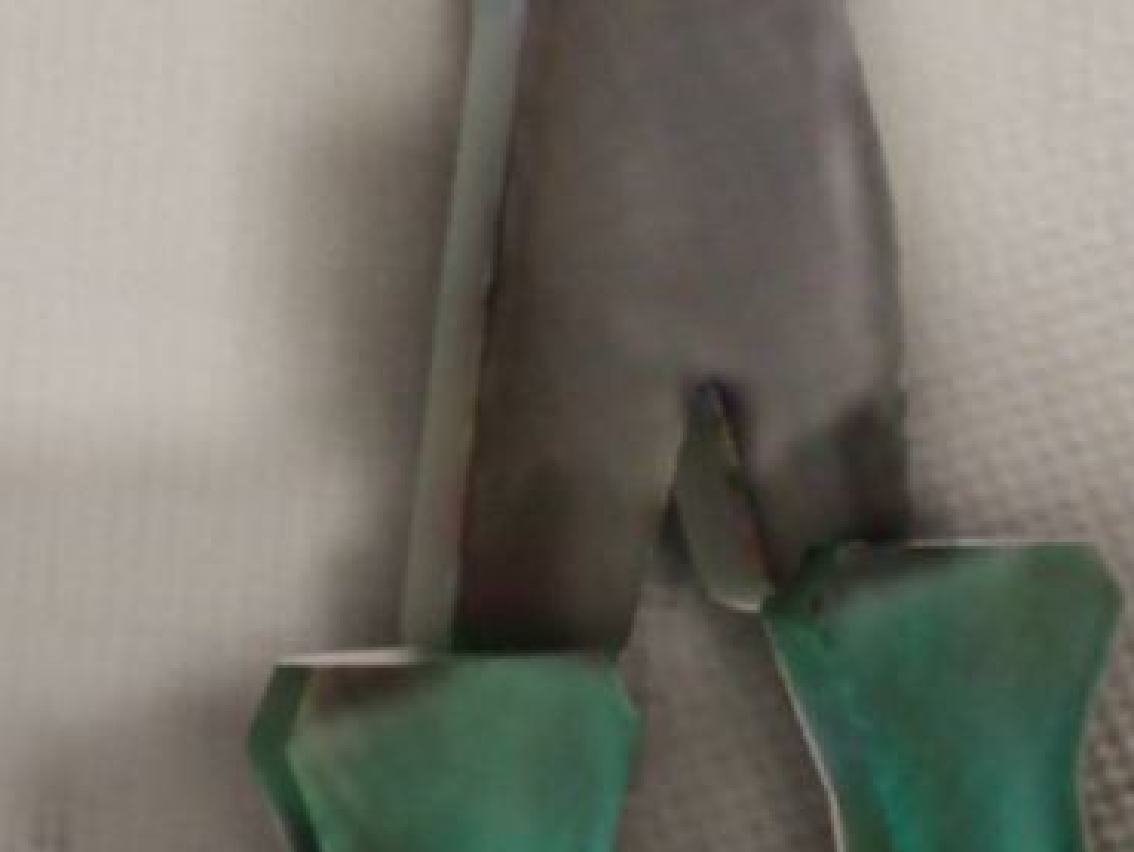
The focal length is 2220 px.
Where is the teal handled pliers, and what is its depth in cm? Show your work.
Location: (657, 347)
Endpoints: (270, 681), (1115, 579)
Size in pixels = √((1115 − 270)² + (681 − 579)²) = 851 px
Physical size ≈ 4.2 cm
Distance = focal length × physical size / size in pixels = 2220 × 4.2 / 851 = 11.0 cm
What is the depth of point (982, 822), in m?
0.107
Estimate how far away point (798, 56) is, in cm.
10.9
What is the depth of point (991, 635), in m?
0.107
